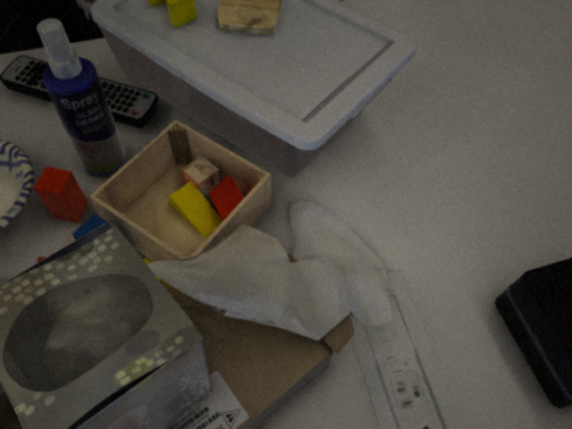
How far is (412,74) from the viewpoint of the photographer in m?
0.730

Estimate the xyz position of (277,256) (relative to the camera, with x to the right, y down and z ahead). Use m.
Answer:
(-0.008, 0.039, 0.502)

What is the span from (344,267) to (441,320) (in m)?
0.110

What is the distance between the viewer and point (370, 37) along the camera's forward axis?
595mm

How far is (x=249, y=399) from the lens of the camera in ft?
1.439

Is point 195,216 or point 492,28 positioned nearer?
point 195,216

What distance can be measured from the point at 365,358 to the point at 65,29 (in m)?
0.731

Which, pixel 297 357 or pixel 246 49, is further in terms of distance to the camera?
pixel 246 49

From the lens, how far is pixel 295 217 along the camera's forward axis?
1.930ft

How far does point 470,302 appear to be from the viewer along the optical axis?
54.4 centimetres

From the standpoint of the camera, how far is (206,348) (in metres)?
0.457

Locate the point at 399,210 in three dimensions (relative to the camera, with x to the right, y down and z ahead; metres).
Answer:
(0.129, -0.005, 0.605)

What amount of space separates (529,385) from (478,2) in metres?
0.593

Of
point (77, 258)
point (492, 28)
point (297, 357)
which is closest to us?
point (77, 258)

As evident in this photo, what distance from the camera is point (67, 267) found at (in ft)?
1.160

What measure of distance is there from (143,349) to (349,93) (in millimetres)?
331

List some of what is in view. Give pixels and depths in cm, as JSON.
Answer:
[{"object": "spray bottle", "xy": [98, 131], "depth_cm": 56.0}, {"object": "crumpled white sheet", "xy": [247, 283], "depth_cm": 46.1}, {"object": "yellow wedge", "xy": [186, 206], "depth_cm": 57.7}]

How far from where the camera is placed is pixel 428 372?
502 millimetres
